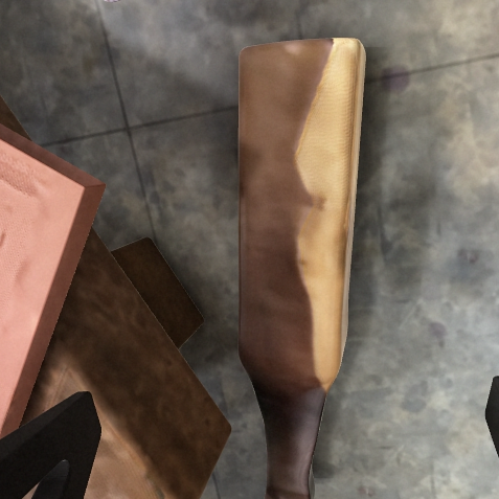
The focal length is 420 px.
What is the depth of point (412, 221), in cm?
27.0
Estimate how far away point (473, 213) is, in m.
0.263
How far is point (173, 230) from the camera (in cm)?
29.5
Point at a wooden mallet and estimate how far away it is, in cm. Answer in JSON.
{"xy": [300, 239], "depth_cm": 22.8}
